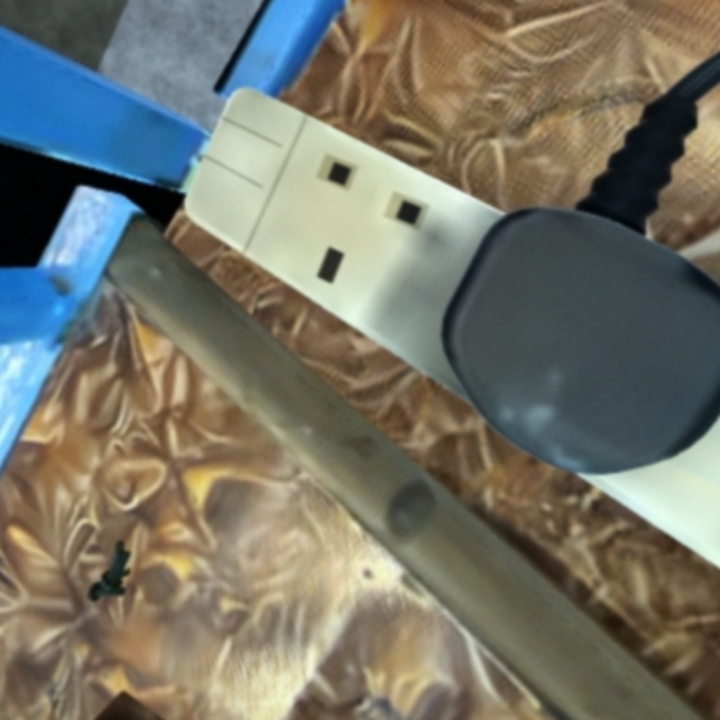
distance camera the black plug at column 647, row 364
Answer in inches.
2.6
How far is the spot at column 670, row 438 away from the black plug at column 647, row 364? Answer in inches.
0.5
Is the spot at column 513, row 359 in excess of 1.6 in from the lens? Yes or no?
yes
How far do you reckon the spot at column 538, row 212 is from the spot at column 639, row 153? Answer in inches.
0.9
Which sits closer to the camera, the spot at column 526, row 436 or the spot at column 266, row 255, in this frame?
spot at column 526, row 436
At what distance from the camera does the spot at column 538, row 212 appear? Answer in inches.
2.7
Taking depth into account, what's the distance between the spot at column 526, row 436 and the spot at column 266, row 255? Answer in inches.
3.3
